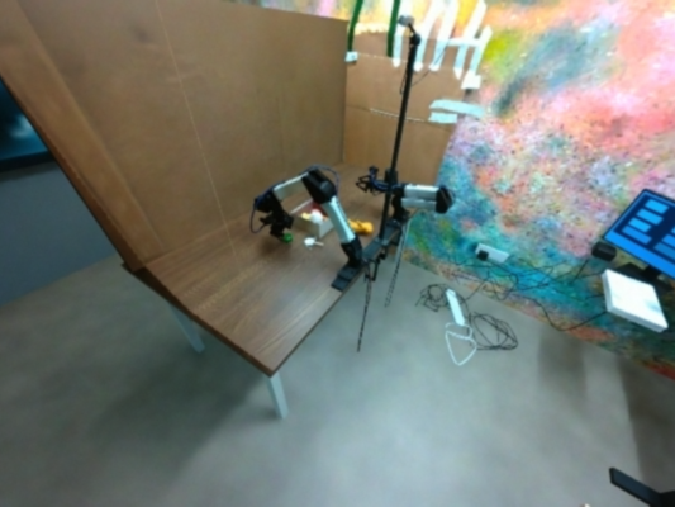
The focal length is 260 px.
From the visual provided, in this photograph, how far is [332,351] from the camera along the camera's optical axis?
5.701 ft

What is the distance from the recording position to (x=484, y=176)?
1.635m

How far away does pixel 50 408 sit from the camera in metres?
1.517

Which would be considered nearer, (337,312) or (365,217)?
(365,217)

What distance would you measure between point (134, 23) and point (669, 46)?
2.036 meters

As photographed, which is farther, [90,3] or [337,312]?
[337,312]

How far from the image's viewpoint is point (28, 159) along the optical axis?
69.90 inches

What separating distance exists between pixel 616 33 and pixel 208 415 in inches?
105.57

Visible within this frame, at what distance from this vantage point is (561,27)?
1.110 meters

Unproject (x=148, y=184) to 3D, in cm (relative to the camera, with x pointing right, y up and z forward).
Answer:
(-72.8, 27.3, 111.9)

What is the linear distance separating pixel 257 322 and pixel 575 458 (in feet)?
5.916

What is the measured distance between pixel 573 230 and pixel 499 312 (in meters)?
0.816

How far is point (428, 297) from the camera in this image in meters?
2.093

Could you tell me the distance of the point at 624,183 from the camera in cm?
123.2

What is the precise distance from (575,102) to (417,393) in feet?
5.917

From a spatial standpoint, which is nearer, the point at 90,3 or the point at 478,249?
the point at 90,3

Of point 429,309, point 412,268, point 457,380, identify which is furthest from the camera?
point 412,268

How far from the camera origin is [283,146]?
161.3cm

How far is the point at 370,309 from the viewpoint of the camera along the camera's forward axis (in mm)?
1994

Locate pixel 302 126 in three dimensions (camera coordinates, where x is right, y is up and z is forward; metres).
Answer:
(-0.201, 0.801, 1.674)

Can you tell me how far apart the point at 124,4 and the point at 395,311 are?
1981 mm

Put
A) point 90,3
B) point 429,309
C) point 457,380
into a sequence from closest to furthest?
1. point 90,3
2. point 457,380
3. point 429,309

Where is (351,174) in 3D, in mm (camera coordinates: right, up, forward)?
(135, 621, 2043)
